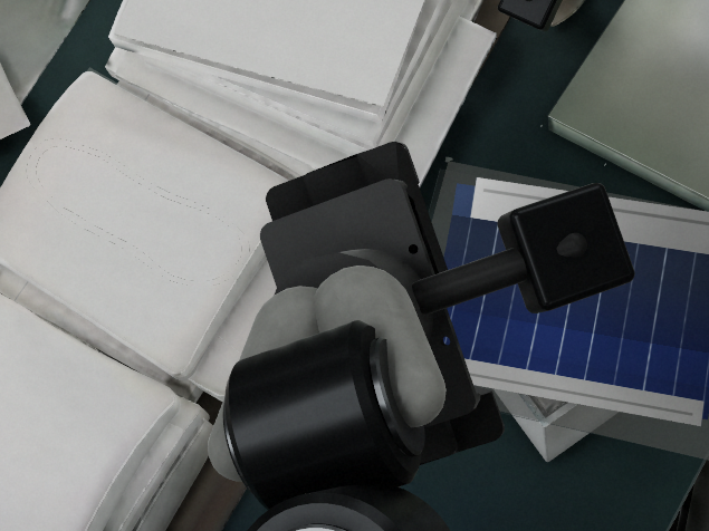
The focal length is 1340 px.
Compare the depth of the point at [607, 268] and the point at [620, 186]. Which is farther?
the point at [620, 186]
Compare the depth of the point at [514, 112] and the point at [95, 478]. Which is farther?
the point at [514, 112]
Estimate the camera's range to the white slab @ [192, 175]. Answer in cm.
111.4 cm
